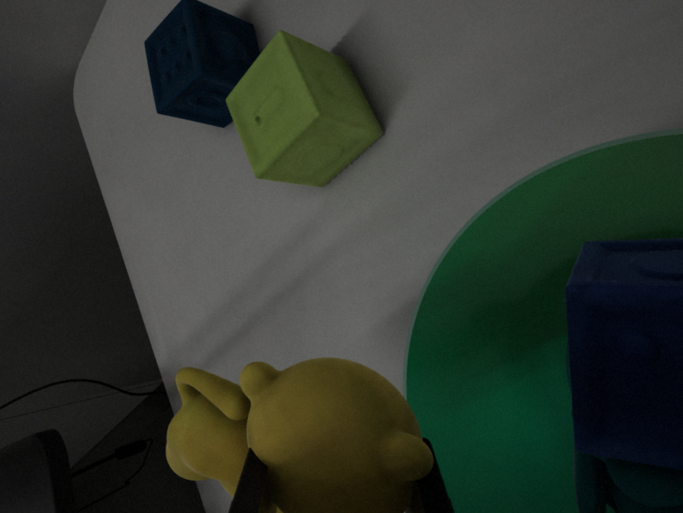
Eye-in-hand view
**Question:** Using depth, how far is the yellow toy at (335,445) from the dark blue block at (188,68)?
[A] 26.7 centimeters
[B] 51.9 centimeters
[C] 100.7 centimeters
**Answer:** A

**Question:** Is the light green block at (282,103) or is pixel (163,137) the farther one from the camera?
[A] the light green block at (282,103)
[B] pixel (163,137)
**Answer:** B

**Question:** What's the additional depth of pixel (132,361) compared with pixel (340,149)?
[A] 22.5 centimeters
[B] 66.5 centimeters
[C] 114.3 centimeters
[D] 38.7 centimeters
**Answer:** C

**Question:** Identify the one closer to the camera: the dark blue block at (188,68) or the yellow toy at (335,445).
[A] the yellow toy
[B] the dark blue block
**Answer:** A

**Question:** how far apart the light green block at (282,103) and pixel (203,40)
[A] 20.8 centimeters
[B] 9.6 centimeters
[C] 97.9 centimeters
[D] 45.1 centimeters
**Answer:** B

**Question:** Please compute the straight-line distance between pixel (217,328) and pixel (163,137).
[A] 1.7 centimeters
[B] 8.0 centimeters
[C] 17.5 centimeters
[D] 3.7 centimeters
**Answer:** C

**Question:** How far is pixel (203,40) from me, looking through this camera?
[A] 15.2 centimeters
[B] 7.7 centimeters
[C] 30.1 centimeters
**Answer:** C

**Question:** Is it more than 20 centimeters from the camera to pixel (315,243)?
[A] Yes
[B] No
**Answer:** A

